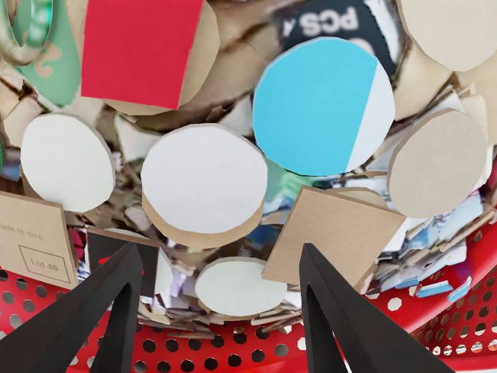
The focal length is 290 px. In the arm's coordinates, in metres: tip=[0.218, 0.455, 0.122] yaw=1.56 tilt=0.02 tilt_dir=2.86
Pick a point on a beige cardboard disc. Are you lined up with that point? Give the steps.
Beige cardboard disc: at (443, 166)
Going straight down, the gripper lands at: (221, 210)
Gap right in the image ≈ 0.098 m
Gap up in the image ≈ 0.031 m
Image right, in the arm's axes = (cos(yaw), sin(yaw)) = (cos(1.56), sin(1.56)) = (0.011, 1.000)
Image up, in the arm's axes = (-sin(yaw), cos(yaw)) = (-1.000, 0.011)
Move = gap right * image right + gap up * image up = 0.098 * (0.011, 1.000) + 0.031 * (-1.000, 0.011) = (-0.030, 0.098) m
Target = tip + move = (0.218, 0.455) + (-0.030, 0.098) = (0.188, 0.553) m
Length of the move = sqrt((-0.030)^2 + 0.098^2) = 0.102 m
Lined up (within 0.02 m)? 0.102 >= 0.02, so no
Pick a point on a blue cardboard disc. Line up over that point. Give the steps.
Blue cardboard disc: at (301, 113)
Going straight down, the gripper lands at: (221, 210)
Gap right in the image ≈ 0.031 m
Gap up in the image ≈ 0.046 m
Image right, in the arm's axes = (cos(yaw), sin(yaw)) = (cos(1.56), sin(1.56)) = (0.011, 1.000)
Image up, in the arm's axes = (-sin(yaw), cos(yaw)) = (-1.000, 0.011)
Move = gap right * image right + gap up * image up = 0.031 * (0.011, 1.000) + 0.046 * (-1.000, 0.011) = (-0.046, 0.032) m
Target = tip + move = (0.218, 0.455) + (-0.046, 0.032) = (0.172, 0.487) m
Length of the move = sqrt((-0.046)^2 + 0.032^2) = 0.056 m
Already lined up (within 0.02 m)? 0.056 >= 0.02, so no
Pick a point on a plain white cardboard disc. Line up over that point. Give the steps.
Plain white cardboard disc: at (201, 159)
Going straight down, the gripper lands at: (221, 210)
Gap right in the image ≈ -0.007 m
Gap up in the image ≈ 0.026 m
Image right, in the arm's axes = (cos(yaw), sin(yaw)) = (cos(1.56), sin(1.56)) = (0.011, 1.000)
Image up, in the arm's axes = (-sin(yaw), cos(yaw)) = (-1.000, 0.011)
Move = gap right * image right + gap up * image up = -0.007 * (0.011, 1.000) + 0.026 * (-1.000, 0.011) = (-0.026, -0.007) m
Target = tip + move = (0.218, 0.455) + (-0.026, -0.007) = (0.192, 0.448) m
Length of the move = sqrt((-0.026)^2 + (-0.007)^2) = 0.027 m
Already lined up (within 0.02 m)? 0.027 >= 0.02, so no
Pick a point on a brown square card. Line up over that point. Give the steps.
Brown square card: at (26, 225)
Going straight down, the gripper lands at: (221, 210)
Gap right in the image ≈ -0.118 m
Gap up in the image ≈ -0.012 m
Image right, in the arm's axes = (cos(yaw), sin(yaw)) = (cos(1.56), sin(1.56)) = (0.011, 1.000)
Image up, in the arm's axes = (-sin(yaw), cos(yaw)) = (-1.000, 0.011)
Move = gap right * image right + gap up * image up = -0.118 * (0.011, 1.000) + (-0.012) * (-1.000, 0.011) = (0.011, -0.118) m
Target = tip + move = (0.218, 0.455) + (0.011, -0.118) = (0.229, 0.337) m
Length of the move = sqrt(0.011^2 + (-0.118)^2) = 0.119 m
Already lined up (within 0.02 m)? 0.119 >= 0.02, so no
